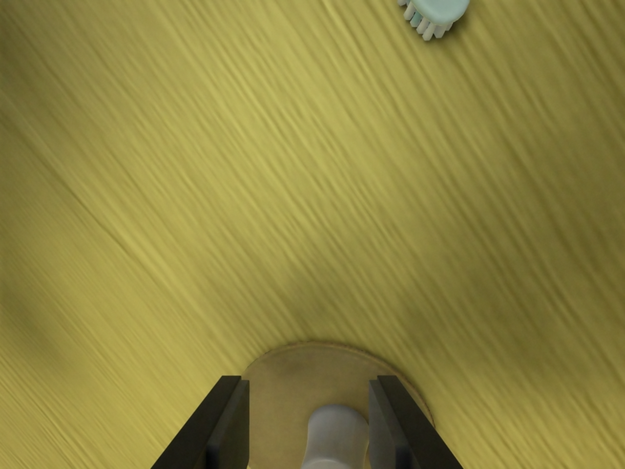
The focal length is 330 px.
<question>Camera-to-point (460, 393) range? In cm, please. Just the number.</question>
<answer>14.2</answer>
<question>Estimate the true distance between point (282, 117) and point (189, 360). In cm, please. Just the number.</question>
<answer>12.6</answer>
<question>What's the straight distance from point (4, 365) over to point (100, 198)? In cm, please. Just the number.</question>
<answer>13.4</answer>
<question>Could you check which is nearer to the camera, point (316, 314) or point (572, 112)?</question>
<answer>point (572, 112)</answer>
